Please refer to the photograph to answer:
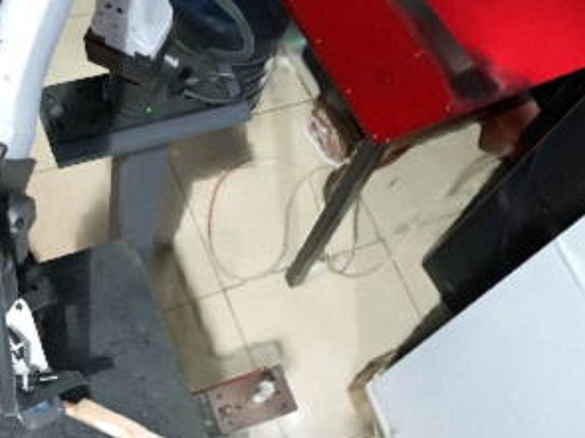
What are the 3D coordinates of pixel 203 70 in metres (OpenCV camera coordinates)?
(-0.101, -0.168, 0.890)

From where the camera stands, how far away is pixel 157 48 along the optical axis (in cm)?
71.3

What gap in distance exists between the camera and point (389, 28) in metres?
1.32

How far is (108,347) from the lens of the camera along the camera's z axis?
74.7 cm

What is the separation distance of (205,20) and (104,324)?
3.147ft

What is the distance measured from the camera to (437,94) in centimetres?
128.1

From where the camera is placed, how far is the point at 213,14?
5.145ft

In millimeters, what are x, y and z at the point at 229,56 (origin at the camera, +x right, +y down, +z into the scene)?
(-71, -180, 874)

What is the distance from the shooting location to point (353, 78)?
1.26m

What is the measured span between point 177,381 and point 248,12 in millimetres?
1003

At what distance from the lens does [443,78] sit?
4.261ft

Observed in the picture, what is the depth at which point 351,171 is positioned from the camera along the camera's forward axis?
1318 millimetres
